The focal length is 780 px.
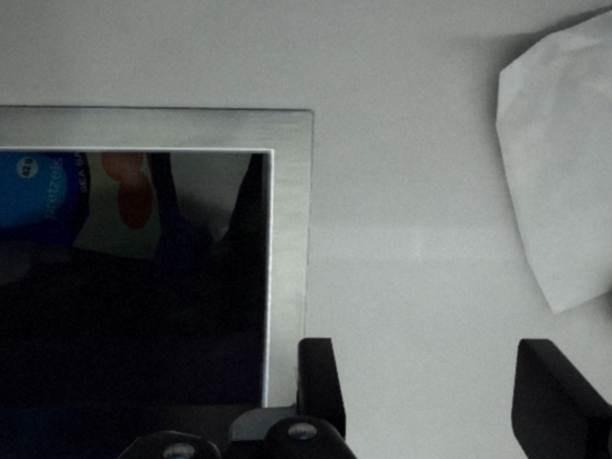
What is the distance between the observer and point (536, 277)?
1.148 ft

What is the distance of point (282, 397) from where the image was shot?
0.362 m

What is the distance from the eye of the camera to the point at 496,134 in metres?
0.327

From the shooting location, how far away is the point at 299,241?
1.097ft

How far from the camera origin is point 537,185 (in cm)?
33.3

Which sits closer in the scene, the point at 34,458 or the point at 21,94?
the point at 21,94

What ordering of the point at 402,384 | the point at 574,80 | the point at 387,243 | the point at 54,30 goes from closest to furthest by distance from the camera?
the point at 54,30 → the point at 574,80 → the point at 387,243 → the point at 402,384

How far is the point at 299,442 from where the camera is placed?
115 mm

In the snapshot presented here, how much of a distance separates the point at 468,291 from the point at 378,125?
8.8cm

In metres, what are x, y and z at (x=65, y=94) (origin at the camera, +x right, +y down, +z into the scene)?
(-0.094, -0.053, 0.304)

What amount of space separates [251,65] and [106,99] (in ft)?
0.191

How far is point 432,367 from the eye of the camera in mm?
365

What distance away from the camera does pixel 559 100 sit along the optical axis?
12.62 inches

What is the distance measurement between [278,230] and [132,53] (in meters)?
0.093

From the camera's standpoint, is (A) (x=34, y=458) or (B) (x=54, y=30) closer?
(B) (x=54, y=30)

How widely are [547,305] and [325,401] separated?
25.0 cm

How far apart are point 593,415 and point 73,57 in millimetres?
238

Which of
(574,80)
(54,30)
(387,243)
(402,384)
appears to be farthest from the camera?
(402,384)

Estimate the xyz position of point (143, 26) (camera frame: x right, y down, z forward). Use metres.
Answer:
(-0.062, -0.078, 0.297)

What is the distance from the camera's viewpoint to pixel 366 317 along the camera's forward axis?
1.156ft

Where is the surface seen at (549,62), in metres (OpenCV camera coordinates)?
(0.098, -0.067, 0.313)

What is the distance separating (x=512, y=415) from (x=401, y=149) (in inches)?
6.83
